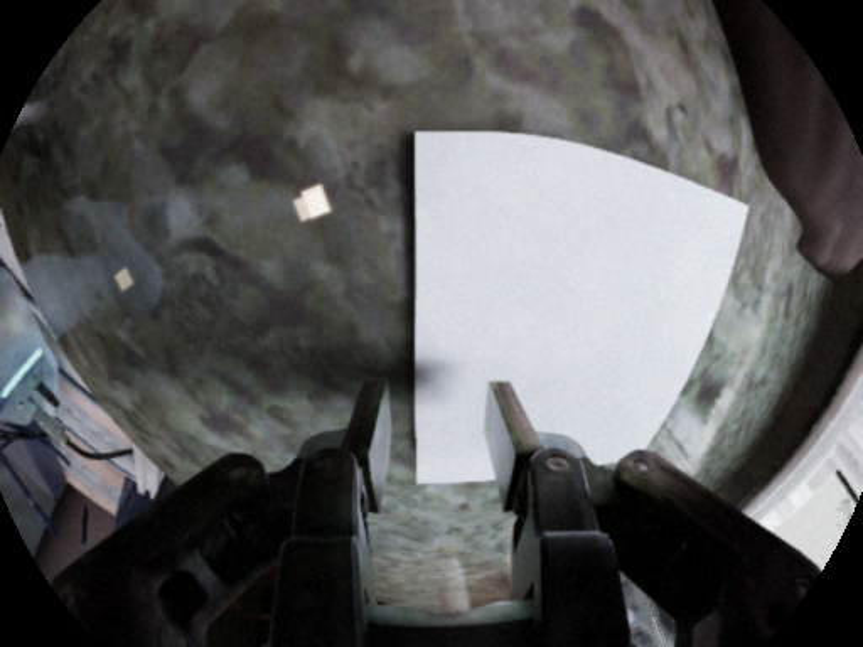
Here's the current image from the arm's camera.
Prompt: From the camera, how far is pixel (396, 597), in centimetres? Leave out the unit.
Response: 33.1

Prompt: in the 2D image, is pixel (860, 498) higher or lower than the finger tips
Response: lower

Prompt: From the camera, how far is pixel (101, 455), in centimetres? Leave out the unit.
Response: 21.3

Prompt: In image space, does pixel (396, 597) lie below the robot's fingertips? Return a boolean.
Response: true

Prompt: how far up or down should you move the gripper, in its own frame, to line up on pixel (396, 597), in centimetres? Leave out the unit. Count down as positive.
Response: 41.0

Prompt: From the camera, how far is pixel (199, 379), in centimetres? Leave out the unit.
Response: 10.9

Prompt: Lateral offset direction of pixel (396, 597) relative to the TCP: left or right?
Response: left

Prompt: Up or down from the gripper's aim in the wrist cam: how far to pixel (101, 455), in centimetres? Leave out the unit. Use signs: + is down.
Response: 16.1

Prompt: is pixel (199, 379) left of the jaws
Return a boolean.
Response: true

